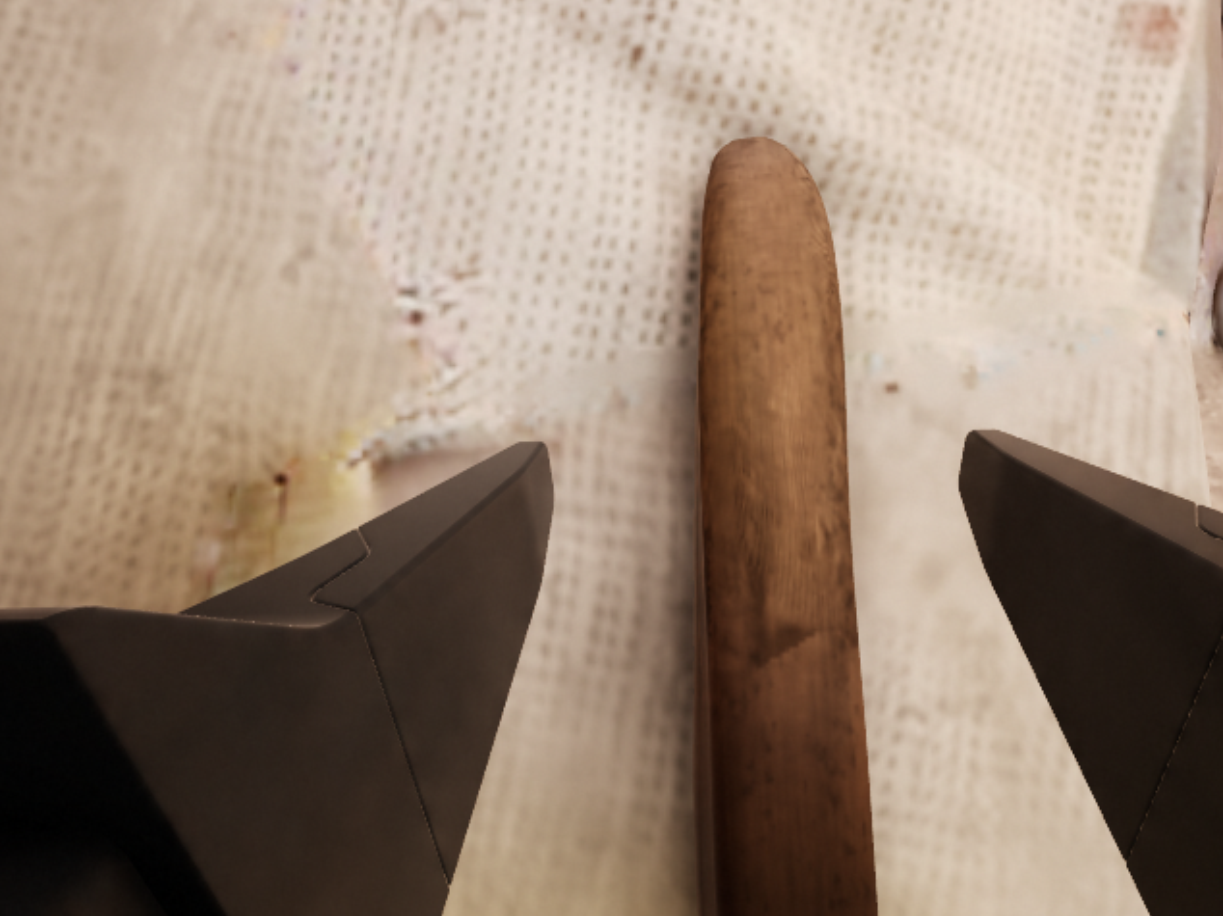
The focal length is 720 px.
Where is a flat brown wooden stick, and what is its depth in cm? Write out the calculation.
Position in the image: (770, 575)
Endpoints: (694, 590), (854, 581)
Span in pixels = √((854 - 694)² + (590 - 581)²) = 160 px
True span ≈ 3.5 cm
Distance = focal length · true span / span in pixels = 720 · 3.5 / 160 = 15.8 cm
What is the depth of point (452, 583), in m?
0.07
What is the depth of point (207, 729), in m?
0.04
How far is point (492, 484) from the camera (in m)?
0.09
